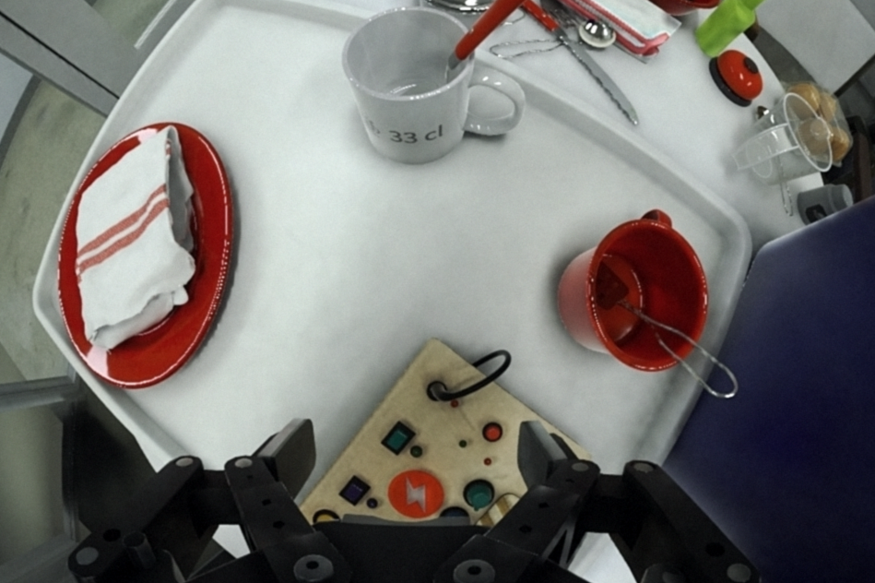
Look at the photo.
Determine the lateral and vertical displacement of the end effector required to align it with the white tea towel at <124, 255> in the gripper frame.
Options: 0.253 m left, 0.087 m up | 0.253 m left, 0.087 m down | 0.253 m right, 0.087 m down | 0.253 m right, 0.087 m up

0.253 m left, 0.087 m up

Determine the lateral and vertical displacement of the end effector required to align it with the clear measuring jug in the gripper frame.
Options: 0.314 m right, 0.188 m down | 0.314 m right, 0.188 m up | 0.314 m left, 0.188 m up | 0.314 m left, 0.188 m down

0.314 m right, 0.188 m up

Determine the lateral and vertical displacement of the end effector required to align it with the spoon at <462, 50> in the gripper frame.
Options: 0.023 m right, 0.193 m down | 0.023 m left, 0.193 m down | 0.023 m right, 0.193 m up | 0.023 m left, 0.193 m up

0.023 m right, 0.193 m up

